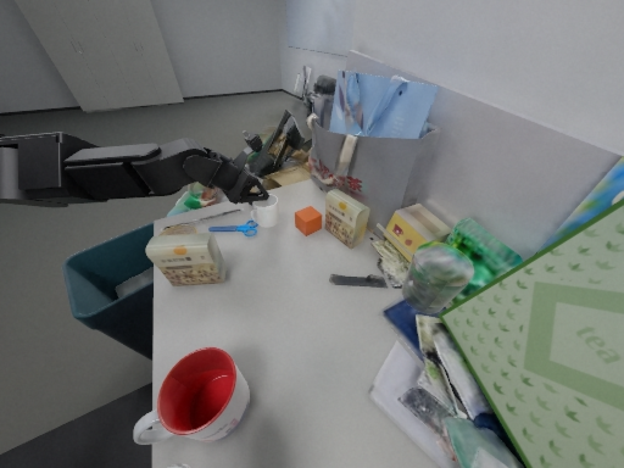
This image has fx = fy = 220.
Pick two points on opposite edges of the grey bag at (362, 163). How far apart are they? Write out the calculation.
Real size ≈ 27.7 cm
Edge pixels: (312, 146), (421, 185)
Apparent size = √((421 - 312)² + (185 - 146)²) = 116 px
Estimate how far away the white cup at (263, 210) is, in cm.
48.9
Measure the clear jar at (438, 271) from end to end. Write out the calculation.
Real size ≈ 13.1 cm
Edge pixels: (414, 308), (455, 247)
Apparent size = √((455 - 414)² + (308 - 247)²) = 73 px
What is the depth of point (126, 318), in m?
0.708
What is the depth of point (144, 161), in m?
0.348
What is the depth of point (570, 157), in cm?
30.2
